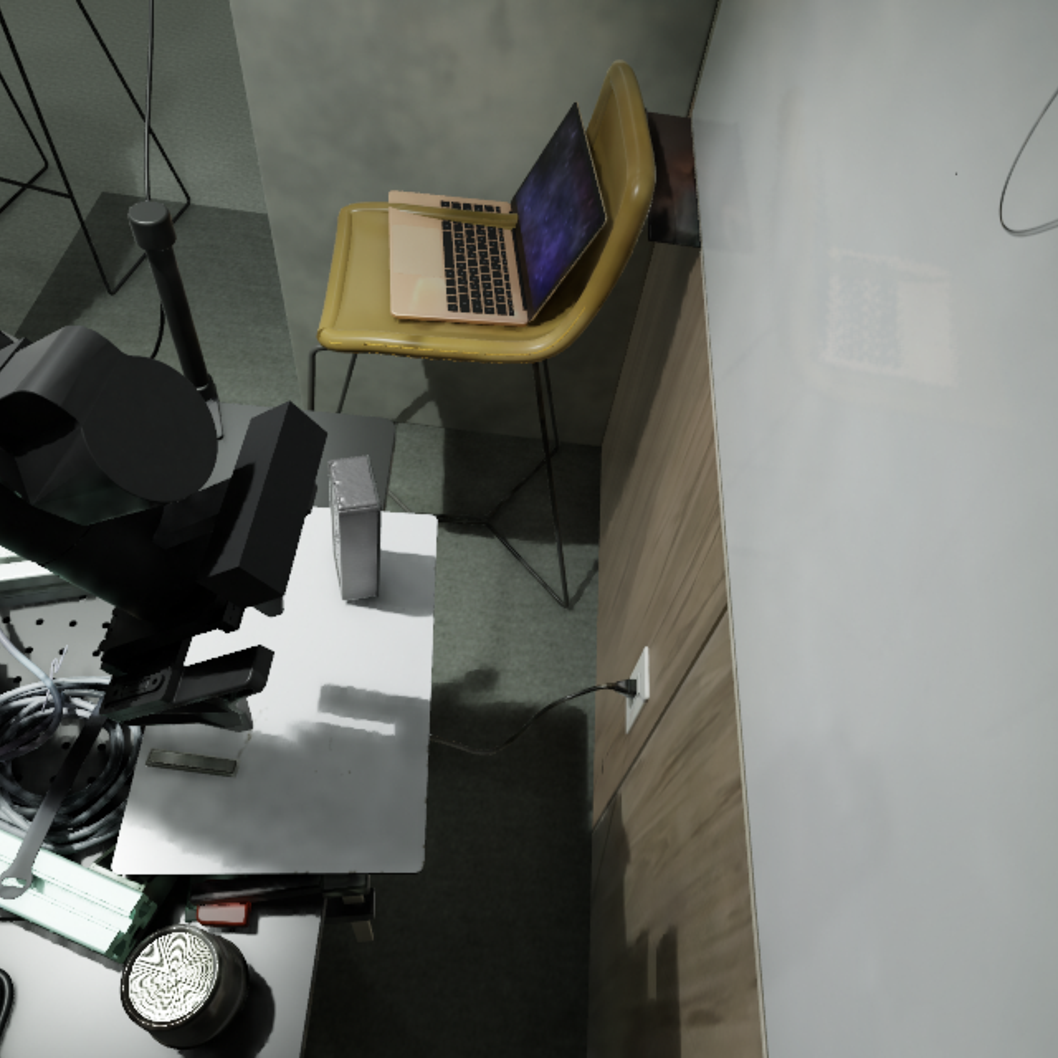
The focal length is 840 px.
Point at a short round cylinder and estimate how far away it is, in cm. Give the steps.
Location: (204, 982)
Endpoints: (146, 1031), (224, 937)
Apparent size = √((224 - 146)² + (1031 - 937)²) = 122 px
Physical size ≈ 7.6 cm
Distance = focal length × physical size / apparent size = 840 × 7.6 / 122 = 52.3 cm
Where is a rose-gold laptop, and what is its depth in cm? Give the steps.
Location: (506, 266)
Endpoints: (390, 292), (599, 190)
Apparent size = √((599 - 390)² + (292 - 190)²) = 233 px
Physical size ≈ 34.3 cm
Distance = focal length × physical size / apparent size = 840 × 34.3 / 233 = 123.7 cm
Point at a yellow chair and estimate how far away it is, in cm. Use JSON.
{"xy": [359, 300], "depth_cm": 126.3}
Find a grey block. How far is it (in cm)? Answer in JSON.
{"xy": [366, 523], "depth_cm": 59.2}
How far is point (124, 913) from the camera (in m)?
0.53
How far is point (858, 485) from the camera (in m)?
0.58
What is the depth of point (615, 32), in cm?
130.9
